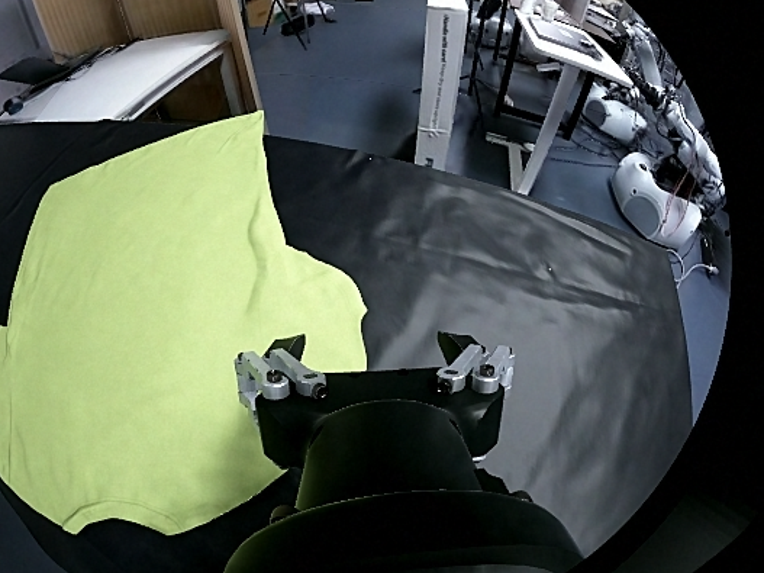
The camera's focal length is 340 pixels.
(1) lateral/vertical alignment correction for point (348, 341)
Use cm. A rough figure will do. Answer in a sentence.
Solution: The planar move that aligns the end effector with point (348, 341) is 2 centimetres to the left and 3 centimetres down.
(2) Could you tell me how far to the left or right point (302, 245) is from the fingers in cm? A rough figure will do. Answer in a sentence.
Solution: The sideways correction needed to align the end effector with point (302, 245) is 7 centimetres to the left.
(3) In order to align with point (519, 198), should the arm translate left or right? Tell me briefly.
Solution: Measured against the claw, point (519, 198) lies right.
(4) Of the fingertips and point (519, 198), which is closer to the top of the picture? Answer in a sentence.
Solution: Point (519, 198) is closer to the top edge than the fingertips.
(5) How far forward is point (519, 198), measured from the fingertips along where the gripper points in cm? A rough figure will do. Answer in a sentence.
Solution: The approach-axis offset between the TCP and point (519, 198) is 21 centimetres.
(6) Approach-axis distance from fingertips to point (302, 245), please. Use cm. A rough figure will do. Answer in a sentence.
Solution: The axial distance from the jaws to point (302, 245) is 16 centimetres.
